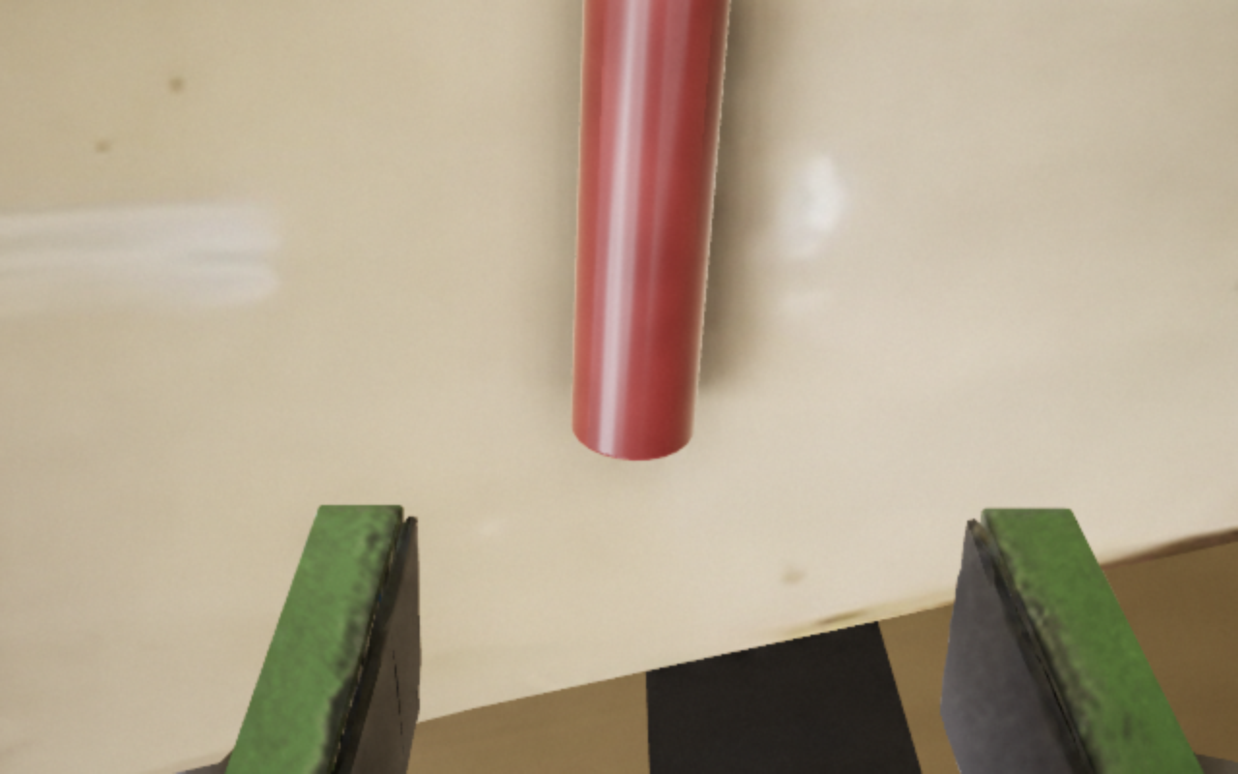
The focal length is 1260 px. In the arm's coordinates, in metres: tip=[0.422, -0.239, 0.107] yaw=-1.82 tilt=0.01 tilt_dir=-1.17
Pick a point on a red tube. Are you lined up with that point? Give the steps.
Red tube: pixel (639, 333)
Going straight down, the gripper lands at: (660, 321)
Error right in the picture ≈ -0.003 m
Error up in the picture ≈ -0.002 m
Picture right, in the arm's axes = (cos(yaw), sin(yaw)) = (cos(-1.82), sin(-1.82)) = (-0.247, -0.969)
Picture up, in the arm's axes = (-sin(yaw), cos(yaw)) = (0.969, -0.247)
Move = error right × picture right + error up × picture up = -0.003 × (-0.247, -0.969) + (-0.002) × (0.969, -0.247) = (-0.001, 0.003) m
New position = tip + move = (0.422, -0.239) + (-0.001, 0.003) = (0.421, -0.236) m
Length of the move = √((-0.001)² + 0.003²) = 0.003 m
Lined up (within 0.02 m)? 0.003 < 0.02, so yes
